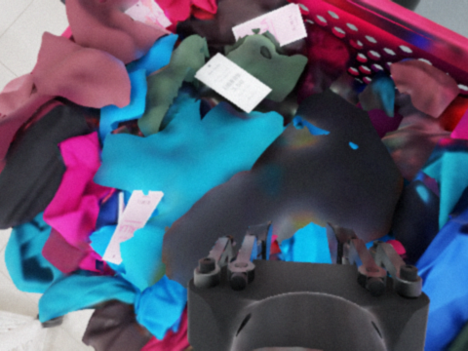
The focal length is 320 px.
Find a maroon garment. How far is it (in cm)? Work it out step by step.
Pixel: (87, 79)
Edge pixels: (75, 103), (91, 48)
Size in pixels = sqrt((91 - 75)**2 + (103 - 48)**2) = 57 px
Physical size ~ 6.3 cm
Depth = focal length * physical size / size in pixels = 320 * 6.3 / 57 = 35.4 cm
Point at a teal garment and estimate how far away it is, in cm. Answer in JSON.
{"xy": [191, 163], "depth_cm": 33.6}
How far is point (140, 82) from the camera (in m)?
0.378
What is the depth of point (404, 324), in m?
0.110
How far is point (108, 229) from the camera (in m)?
0.339
